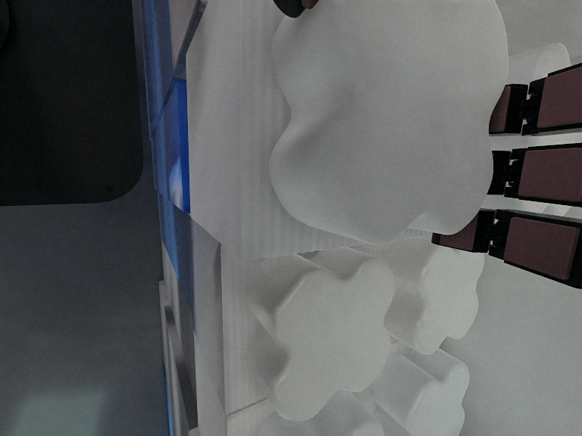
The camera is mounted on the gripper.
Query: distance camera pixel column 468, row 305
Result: About 0.298 meters
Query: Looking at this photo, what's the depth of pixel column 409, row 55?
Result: About 0.105 meters
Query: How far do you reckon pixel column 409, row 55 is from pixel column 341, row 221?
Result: About 0.071 meters
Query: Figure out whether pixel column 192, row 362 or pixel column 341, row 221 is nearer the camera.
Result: Pixel column 341, row 221
